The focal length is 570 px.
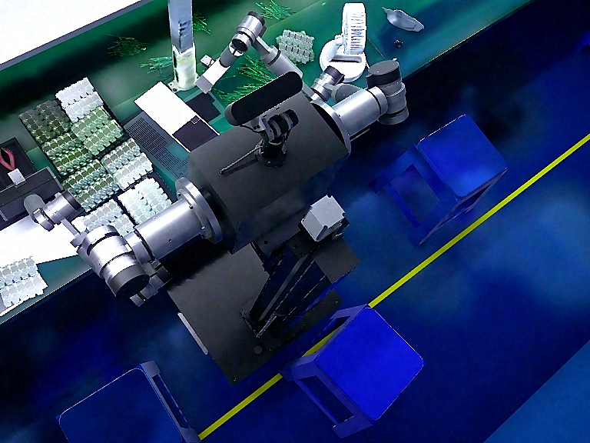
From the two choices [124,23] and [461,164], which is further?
[461,164]

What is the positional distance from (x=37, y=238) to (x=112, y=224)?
0.674ft

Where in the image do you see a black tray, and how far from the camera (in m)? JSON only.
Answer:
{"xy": [126, 212], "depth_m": 1.619}

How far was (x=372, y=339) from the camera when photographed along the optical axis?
192.8 centimetres

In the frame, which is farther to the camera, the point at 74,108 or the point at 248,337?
the point at 248,337

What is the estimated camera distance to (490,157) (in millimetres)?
2250

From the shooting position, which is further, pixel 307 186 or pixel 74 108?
pixel 74 108

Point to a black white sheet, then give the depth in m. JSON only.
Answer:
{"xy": [181, 131], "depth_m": 1.740}

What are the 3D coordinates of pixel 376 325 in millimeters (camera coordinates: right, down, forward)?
(281, 357, 1946)

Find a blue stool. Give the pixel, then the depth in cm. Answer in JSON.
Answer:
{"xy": [130, 407], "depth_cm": 173.1}

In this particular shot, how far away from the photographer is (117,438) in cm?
169.7

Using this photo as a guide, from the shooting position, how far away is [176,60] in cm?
165.3

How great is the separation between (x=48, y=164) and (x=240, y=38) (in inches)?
26.38

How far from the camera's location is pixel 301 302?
1.497 meters

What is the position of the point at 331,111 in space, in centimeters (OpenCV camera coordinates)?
(8.0, -24.1, 123.8)

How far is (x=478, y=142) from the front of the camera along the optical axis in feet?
7.423

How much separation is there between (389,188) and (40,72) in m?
1.461

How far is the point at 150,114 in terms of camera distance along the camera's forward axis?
68.57 inches

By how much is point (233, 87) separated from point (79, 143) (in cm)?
50.6

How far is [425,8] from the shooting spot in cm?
206.8
